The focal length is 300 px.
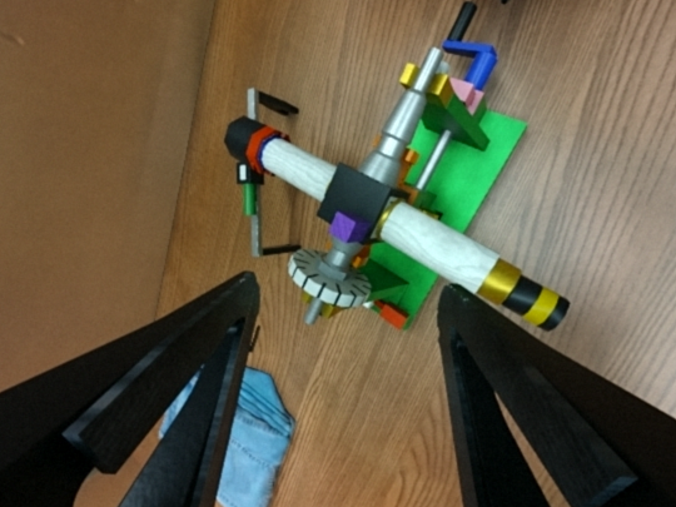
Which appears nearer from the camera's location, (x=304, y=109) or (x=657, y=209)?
(x=657, y=209)

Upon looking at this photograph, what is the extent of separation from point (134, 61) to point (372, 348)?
1.730 feet

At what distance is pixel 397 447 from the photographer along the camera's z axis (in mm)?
405

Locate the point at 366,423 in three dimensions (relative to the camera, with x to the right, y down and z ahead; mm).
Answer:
(39, 230, 425)

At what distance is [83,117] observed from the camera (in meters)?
0.408

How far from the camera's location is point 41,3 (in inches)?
13.12

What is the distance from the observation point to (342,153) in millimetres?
395

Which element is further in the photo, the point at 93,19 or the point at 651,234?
the point at 93,19

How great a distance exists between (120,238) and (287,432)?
0.420 meters

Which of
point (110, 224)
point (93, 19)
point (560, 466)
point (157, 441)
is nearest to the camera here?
point (560, 466)

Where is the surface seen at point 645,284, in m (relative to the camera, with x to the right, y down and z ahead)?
(0.275, 0.027, 0.265)

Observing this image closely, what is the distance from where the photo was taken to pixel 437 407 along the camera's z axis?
37.2 cm

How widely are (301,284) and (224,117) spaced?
41.4 centimetres

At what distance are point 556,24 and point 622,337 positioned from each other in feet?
0.986

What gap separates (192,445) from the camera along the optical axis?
72 mm

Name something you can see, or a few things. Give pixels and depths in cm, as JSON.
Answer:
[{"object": "white cylinder", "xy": [421, 238], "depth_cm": 18.0}, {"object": "bar", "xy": [247, 182], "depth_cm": 35.2}, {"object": "crank", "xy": [477, 75], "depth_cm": 25.4}, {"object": "shaft", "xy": [348, 188], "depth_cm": 19.4}]

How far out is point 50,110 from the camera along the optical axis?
38.0 centimetres

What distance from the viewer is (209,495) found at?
7.1 centimetres
